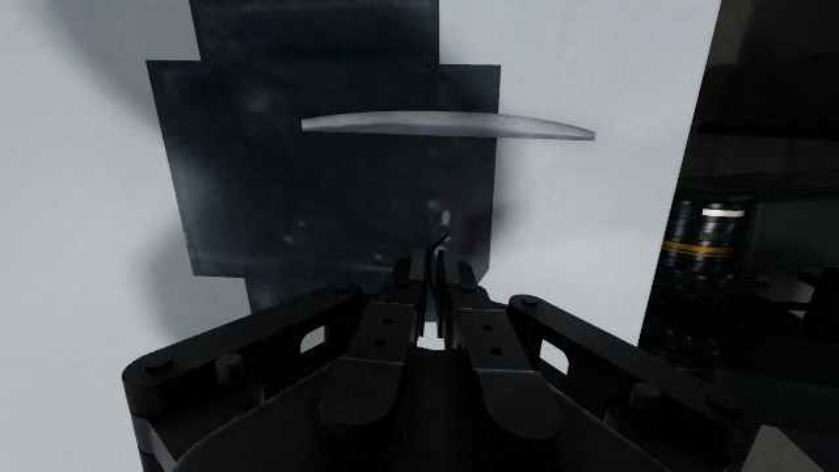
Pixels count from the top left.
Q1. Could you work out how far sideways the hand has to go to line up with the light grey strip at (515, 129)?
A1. 3.6 cm to the right or so.

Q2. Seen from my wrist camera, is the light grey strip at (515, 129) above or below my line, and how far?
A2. About 6.0 cm up.

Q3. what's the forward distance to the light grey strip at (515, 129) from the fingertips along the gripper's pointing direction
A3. 2.5 cm or so.

